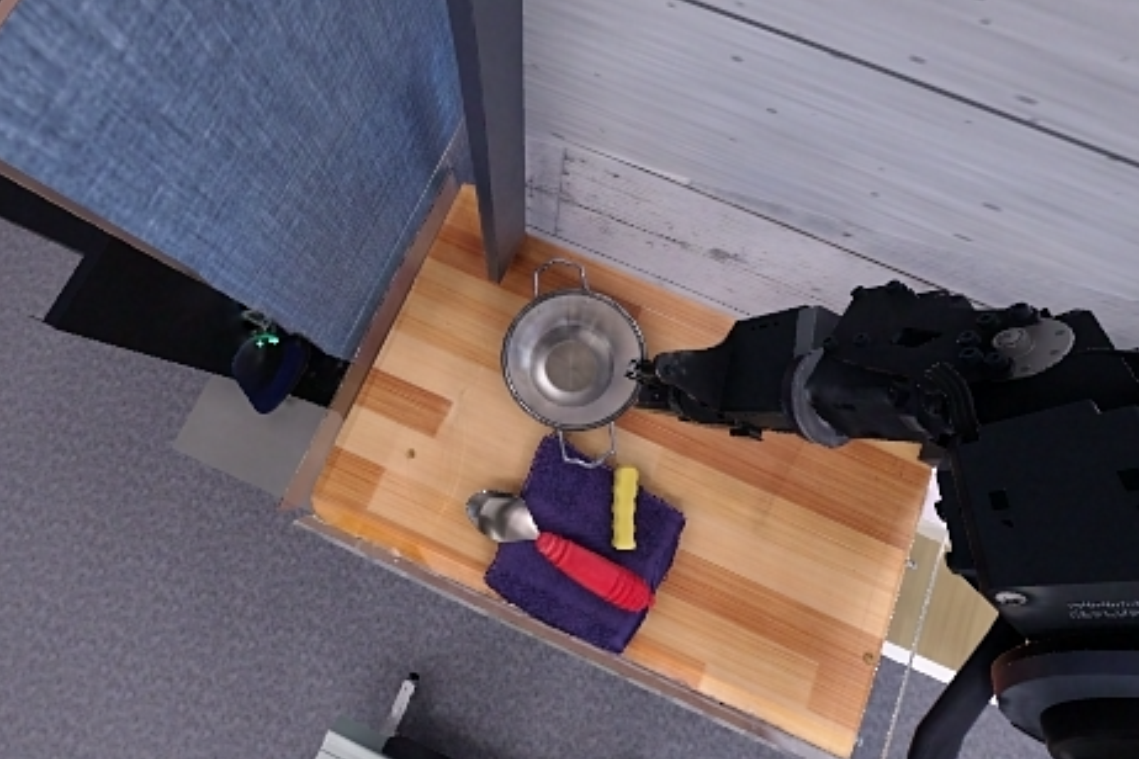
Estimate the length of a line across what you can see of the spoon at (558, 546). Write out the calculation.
Real span ~ 13.6 cm
Opposite edges: (468, 498), (655, 599)
Span in the image = sqrt((655 - 468)**2 + (599 - 498)**2) = 213 px
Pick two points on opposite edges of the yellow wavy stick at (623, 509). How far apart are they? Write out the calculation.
Real span ~ 5.2 cm
Opposite edges: (622, 549), (625, 465)
Span in the image = sqrt((625 - 622)**2 + (549 - 465)**2) = 84 px
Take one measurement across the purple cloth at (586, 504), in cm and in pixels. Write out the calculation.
Real span ~ 11.0 cm
Opposite edges: (530, 473), (675, 555)
Span in the image = sqrt((675 - 530)**2 + (555 - 473)**2) = 167 px
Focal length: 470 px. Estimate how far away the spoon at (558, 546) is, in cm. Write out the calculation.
Depth = focal length * real span / span in the image = 470 * 13.6 / 213 = 30.0 cm
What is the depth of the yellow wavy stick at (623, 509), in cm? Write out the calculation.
Depth = focal length * real span / span in the image = 470 * 5.2 / 84 = 29.1 cm
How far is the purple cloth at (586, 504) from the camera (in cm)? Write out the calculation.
Depth = focal length * real span / span in the image = 470 * 11.0 / 167 = 31.0 cm
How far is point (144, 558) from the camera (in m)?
0.888
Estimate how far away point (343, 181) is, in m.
0.260
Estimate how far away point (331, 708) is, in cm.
85.0
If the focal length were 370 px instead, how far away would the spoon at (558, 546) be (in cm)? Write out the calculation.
Depth = focal length * real span / span in the image = 370 * 13.6 / 213 = 23.6 cm
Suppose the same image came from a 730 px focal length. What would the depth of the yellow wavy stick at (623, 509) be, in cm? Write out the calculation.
Depth = focal length * real span / span in the image = 730 * 5.2 / 84 = 45.2 cm
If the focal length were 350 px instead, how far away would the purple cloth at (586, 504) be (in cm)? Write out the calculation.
Depth = focal length * real span / span in the image = 350 * 11.0 / 167 = 23.1 cm
